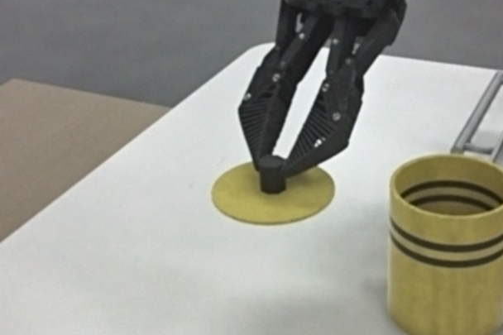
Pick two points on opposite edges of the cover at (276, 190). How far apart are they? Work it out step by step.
Real size ≈ 8.8 cm
Edges: (211, 190), (335, 190)
Size in the image = 335 − 211 = 124 px
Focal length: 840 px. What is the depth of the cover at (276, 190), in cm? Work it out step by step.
Distance from the camera = focal length × real size / size in the image = 840 × 8.8 / 124 = 59.6 cm
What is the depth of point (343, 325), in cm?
59.2
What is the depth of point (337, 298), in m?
0.619
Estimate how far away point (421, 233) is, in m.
0.535
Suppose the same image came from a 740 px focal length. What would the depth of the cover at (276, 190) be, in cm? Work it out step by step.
Distance from the camera = focal length × real size / size in the image = 740 × 8.8 / 124 = 52.5 cm
